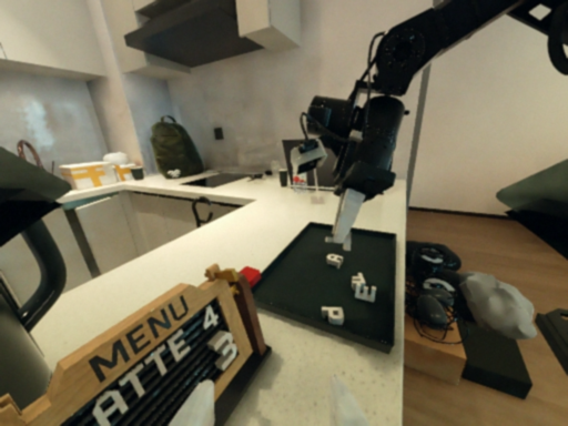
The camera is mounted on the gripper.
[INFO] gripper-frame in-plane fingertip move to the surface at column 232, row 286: 5.6 cm to the left, 2.4 cm down.
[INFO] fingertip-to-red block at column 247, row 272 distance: 19.4 cm.
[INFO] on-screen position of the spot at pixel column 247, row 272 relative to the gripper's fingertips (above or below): Above.
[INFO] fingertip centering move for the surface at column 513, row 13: 26.5 cm to the right, 28.9 cm up.
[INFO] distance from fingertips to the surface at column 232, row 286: 17.6 cm.
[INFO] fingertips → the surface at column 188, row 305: 14.0 cm.
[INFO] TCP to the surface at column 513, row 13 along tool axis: 17.6 cm.
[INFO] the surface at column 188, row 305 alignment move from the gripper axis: 8.4 cm to the left, 1.9 cm down.
